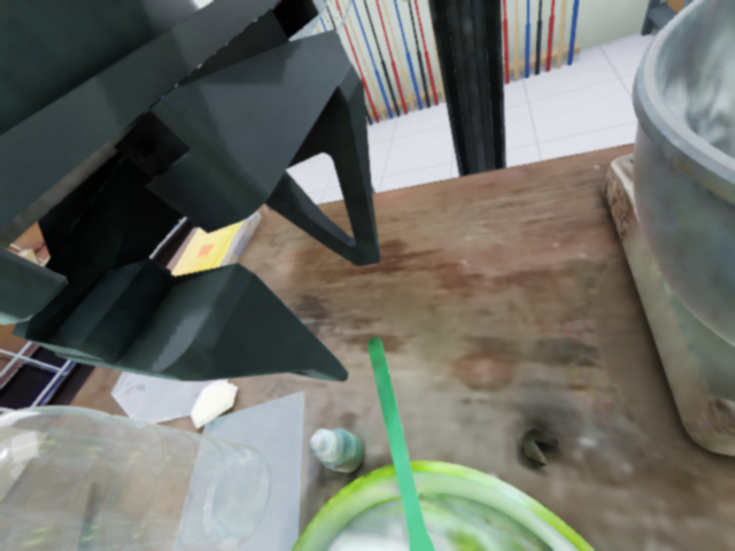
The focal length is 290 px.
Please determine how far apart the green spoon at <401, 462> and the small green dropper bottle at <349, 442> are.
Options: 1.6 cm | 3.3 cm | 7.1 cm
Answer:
7.1 cm
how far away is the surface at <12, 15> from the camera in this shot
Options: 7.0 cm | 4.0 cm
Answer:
4.0 cm
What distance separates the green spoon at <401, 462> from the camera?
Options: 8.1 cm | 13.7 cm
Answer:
13.7 cm
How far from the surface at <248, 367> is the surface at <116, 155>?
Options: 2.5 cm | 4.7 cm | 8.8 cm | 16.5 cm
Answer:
8.8 cm
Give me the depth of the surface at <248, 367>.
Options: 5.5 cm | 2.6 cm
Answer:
5.5 cm
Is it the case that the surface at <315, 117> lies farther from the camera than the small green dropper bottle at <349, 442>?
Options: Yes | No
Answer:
No
